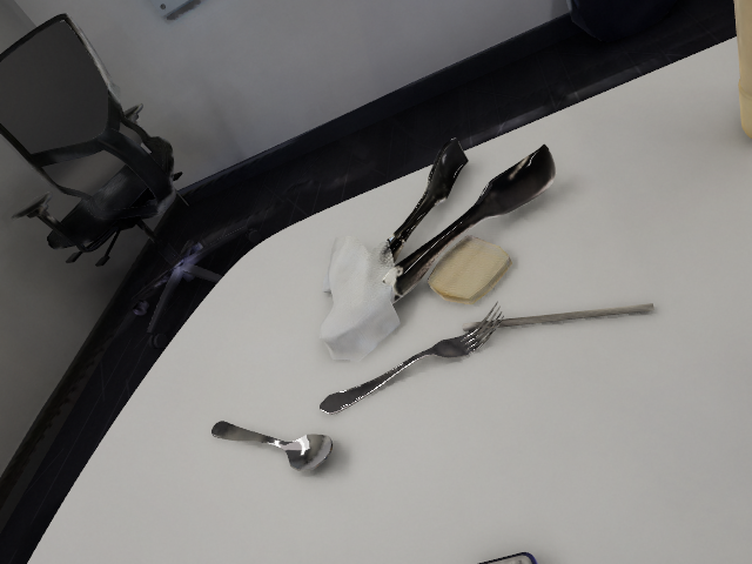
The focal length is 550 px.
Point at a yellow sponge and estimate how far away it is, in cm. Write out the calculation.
Position in the image: (452, 279)
Edges: (441, 297), (494, 244)
Span in pixels = sqrt((494 - 441)^2 + (297 - 244)^2) = 75 px
Real span ≈ 7.3 cm
Depth = focal length * real span / span in pixels = 550 * 7.3 / 75 = 53.5 cm
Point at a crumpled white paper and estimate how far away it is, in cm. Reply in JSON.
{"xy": [347, 319], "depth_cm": 51.5}
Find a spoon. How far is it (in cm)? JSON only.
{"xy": [300, 454], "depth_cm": 46.5}
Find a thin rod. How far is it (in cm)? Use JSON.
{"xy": [650, 306], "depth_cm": 40.2}
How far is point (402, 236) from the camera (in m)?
0.60
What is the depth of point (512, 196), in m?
0.54
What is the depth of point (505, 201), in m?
0.54
